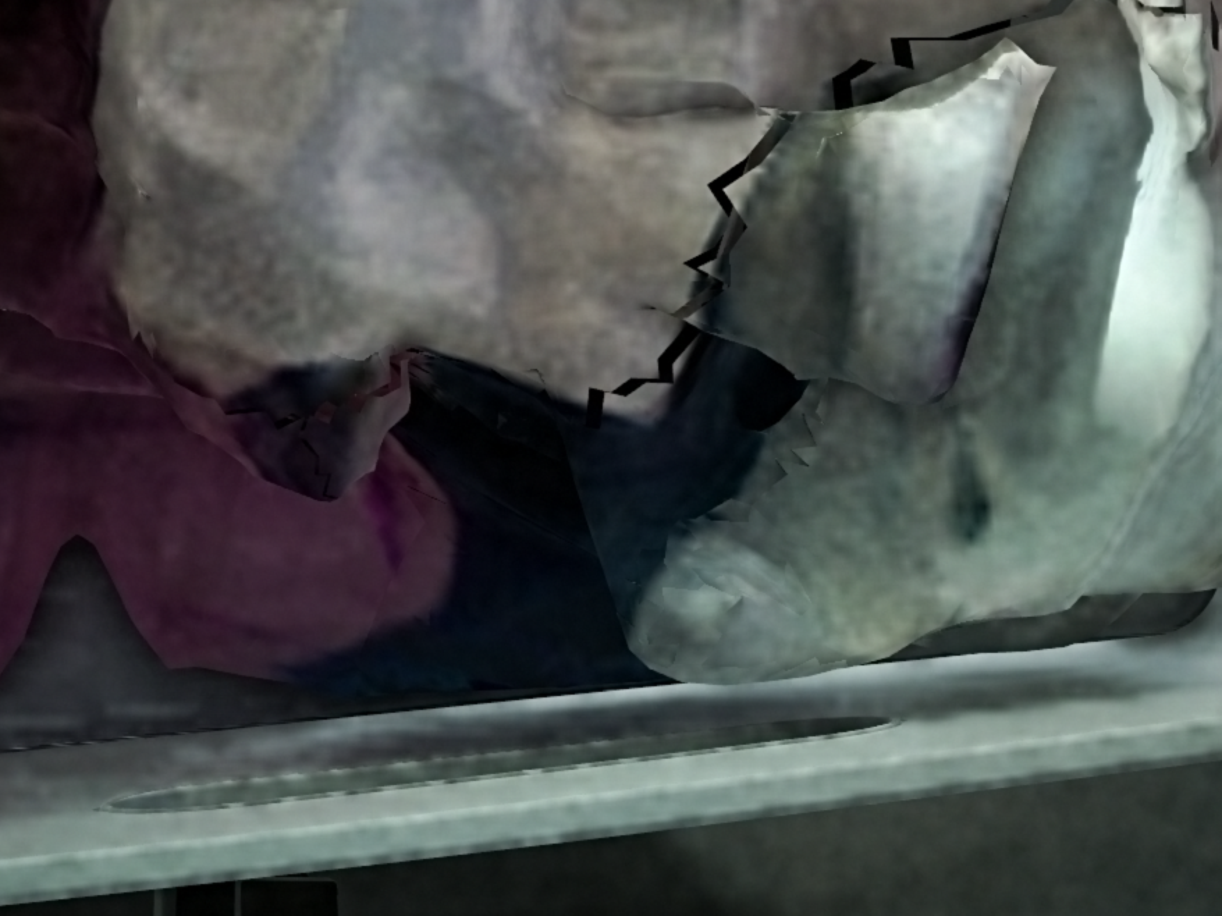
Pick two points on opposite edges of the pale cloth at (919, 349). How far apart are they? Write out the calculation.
Physical size ≈ 7.8 cm
Endpoints: (919, 40), (919, 645)
Apparent size = 645 - 40 = 605 px
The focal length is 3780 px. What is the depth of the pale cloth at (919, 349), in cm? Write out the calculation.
Depth = focal length * physical size / apparent size = 3780 * 7.8 / 605 = 48.7 cm
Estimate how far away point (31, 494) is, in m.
0.549
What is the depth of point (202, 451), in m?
0.537
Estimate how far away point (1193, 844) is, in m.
1.377
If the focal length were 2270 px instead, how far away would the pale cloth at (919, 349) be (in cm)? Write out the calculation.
Depth = focal length * physical size / apparent size = 2270 * 7.8 / 605 = 29.3 cm
